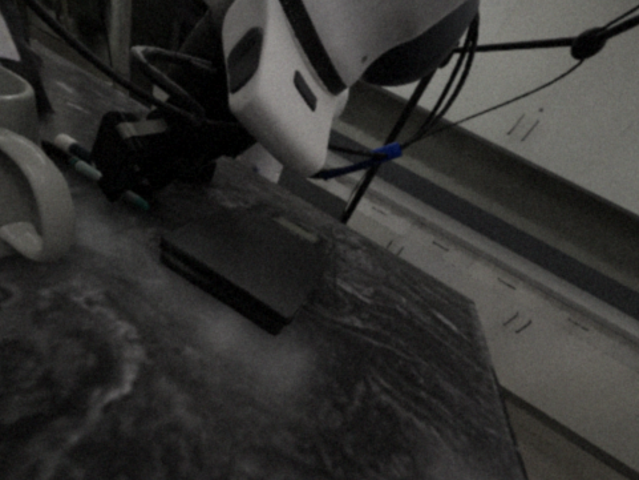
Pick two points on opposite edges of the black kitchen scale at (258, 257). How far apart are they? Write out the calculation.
Actual size ≈ 12.8 cm
Opposite edges: (193, 219), (310, 294)
Size in pixels = √((310 − 193)² + (294 − 219)²) = 139 px
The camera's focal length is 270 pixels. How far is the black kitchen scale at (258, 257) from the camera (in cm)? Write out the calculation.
Distance = focal length × actual size ÷ size in pixels = 270 × 12.8 ÷ 139 = 24.9 cm
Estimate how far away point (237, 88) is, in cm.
13.0
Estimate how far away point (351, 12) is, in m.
0.133
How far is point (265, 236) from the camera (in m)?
0.277
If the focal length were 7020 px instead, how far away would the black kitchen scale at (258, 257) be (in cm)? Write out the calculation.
Distance = focal length × actual size ÷ size in pixels = 7020 × 12.8 ÷ 139 = 646.4 cm
